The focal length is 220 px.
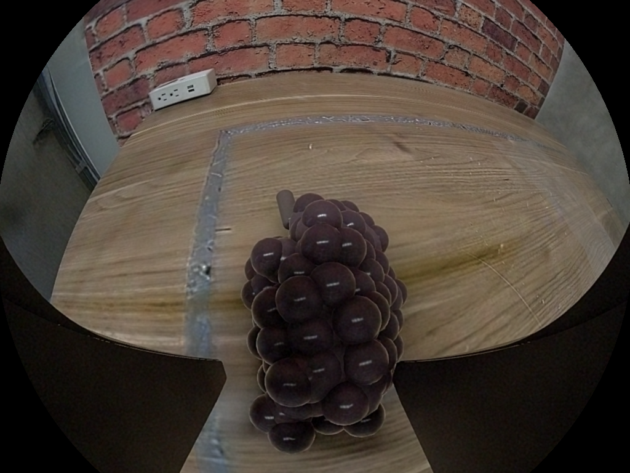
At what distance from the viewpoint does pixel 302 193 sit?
0.182m

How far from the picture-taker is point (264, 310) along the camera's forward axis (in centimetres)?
8.0

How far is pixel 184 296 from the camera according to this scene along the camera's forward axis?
128mm

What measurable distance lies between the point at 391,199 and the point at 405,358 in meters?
0.126

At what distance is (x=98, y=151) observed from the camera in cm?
90.4

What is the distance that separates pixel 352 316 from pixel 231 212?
135mm

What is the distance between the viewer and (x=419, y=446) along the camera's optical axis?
7.5 centimetres

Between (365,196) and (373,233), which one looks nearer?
(373,233)

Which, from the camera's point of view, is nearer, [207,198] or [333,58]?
[207,198]

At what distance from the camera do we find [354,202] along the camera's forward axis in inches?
6.96

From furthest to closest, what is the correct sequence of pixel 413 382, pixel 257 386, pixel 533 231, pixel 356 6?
pixel 356 6
pixel 533 231
pixel 257 386
pixel 413 382

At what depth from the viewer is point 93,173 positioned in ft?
3.221

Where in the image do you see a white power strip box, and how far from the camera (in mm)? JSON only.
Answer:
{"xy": [165, 93], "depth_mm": 309}

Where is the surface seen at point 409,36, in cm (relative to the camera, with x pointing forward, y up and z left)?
(34.1, 48.4, -22.9)

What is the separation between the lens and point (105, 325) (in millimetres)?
107

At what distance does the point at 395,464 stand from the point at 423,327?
0.090m

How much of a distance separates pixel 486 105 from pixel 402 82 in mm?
302

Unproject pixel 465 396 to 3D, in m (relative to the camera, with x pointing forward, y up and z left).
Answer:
(0.034, -0.038, -0.036)
